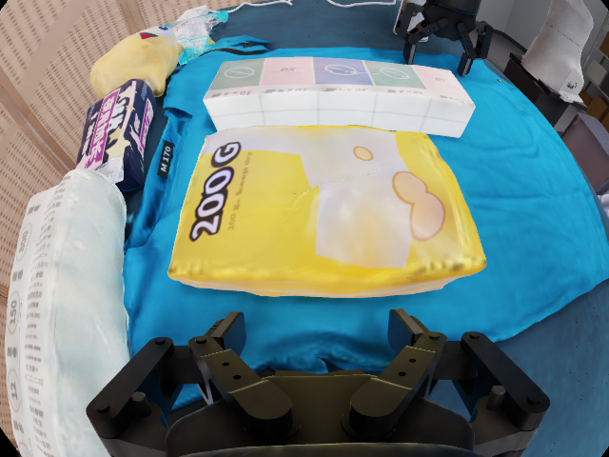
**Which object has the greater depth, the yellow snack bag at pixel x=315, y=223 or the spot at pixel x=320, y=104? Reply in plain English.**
That would be the spot at pixel x=320, y=104.

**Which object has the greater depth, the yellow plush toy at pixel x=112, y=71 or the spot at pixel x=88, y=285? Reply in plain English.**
That would be the yellow plush toy at pixel x=112, y=71.

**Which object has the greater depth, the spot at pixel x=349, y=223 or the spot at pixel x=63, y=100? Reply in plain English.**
That would be the spot at pixel x=63, y=100.

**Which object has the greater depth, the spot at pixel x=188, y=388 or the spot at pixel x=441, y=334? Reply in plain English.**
That would be the spot at pixel x=188, y=388.

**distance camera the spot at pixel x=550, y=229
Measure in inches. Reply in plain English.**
Looks like 7 inches.

